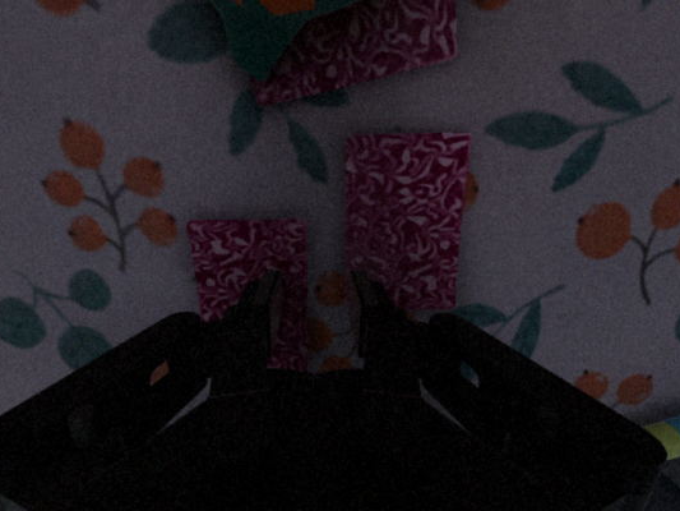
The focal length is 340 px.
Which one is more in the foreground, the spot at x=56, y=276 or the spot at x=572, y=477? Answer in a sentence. The spot at x=572, y=477 is the nearer one.
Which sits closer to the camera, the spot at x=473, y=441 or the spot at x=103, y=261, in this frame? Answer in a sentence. The spot at x=473, y=441 is nearer the lens.
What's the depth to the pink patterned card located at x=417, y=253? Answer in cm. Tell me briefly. Around 17.5 cm.
